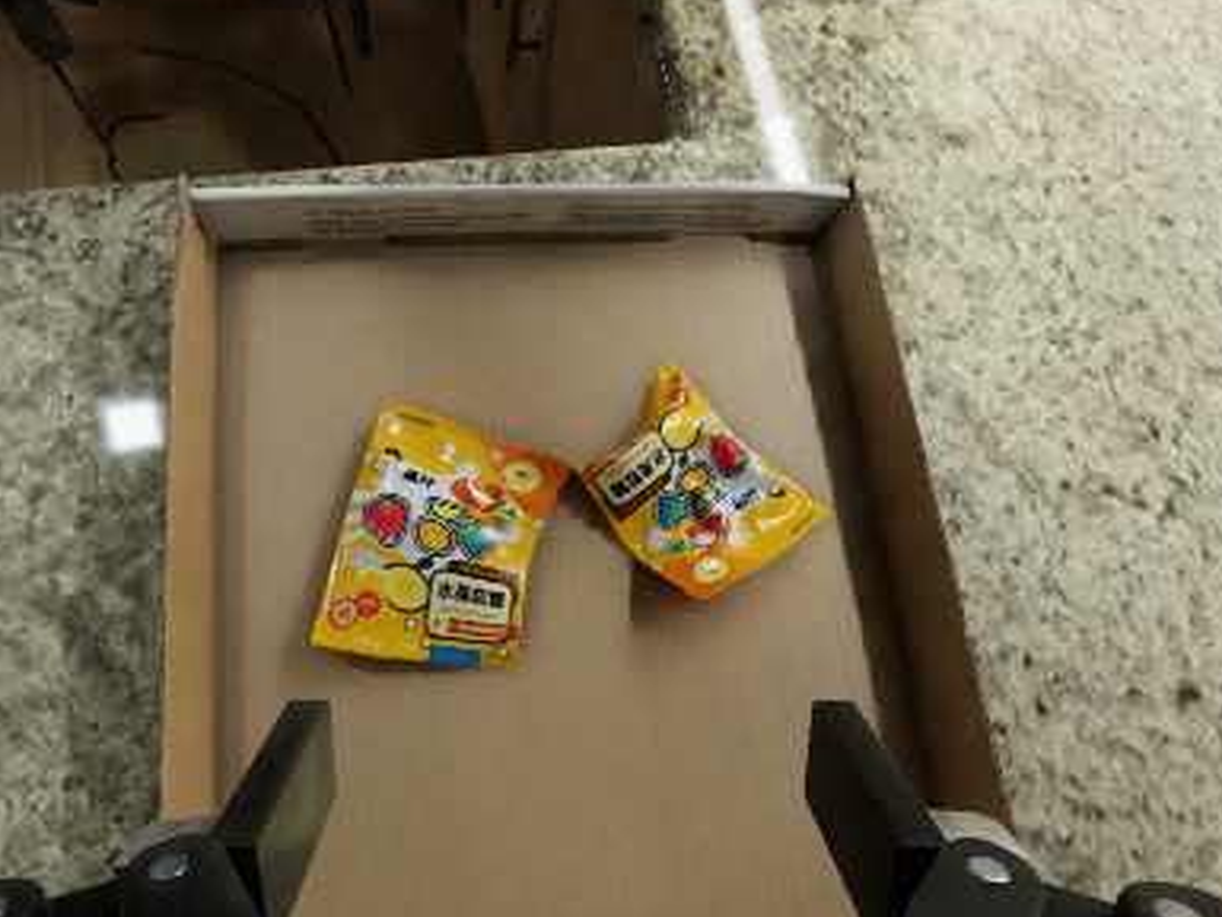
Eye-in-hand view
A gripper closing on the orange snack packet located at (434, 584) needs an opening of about 0.083 metres.
